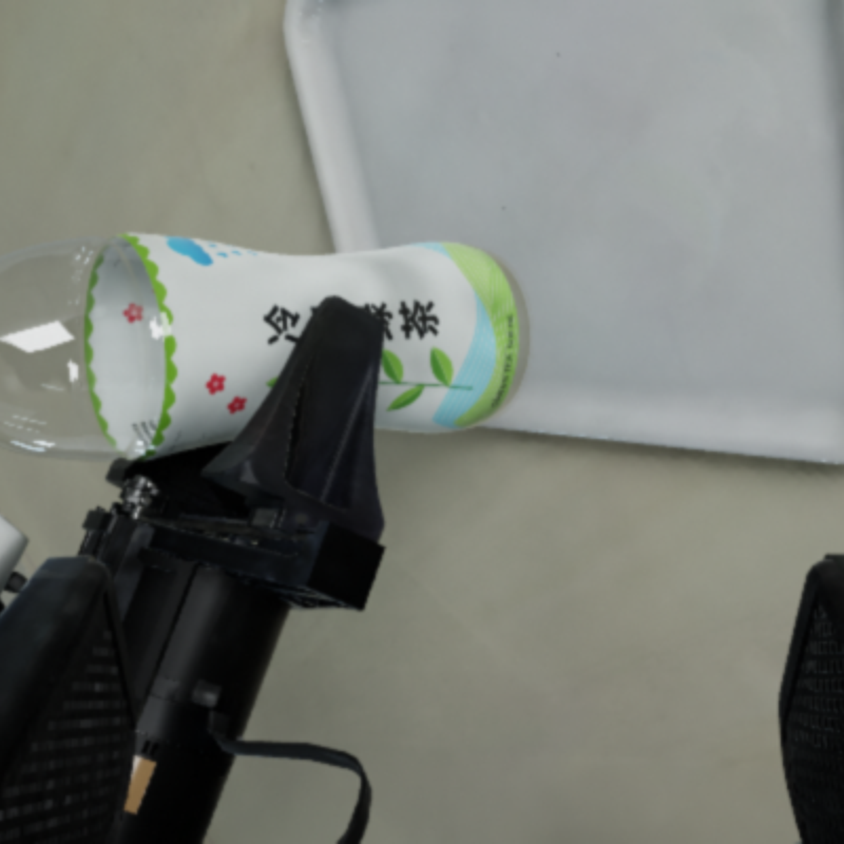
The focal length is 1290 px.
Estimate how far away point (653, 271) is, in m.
0.471
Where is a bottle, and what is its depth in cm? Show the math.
Location: (167, 309)
Edges: (199, 238), (215, 442)
Size in pixels = sqrt((215 - 199)^2 + (442 - 238)^2) = 205 px
True size ≈ 6.3 cm
Distance = focal length * true size / size in pixels = 1290 * 6.3 / 205 = 39.6 cm
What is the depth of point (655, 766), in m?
0.580
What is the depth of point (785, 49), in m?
0.404
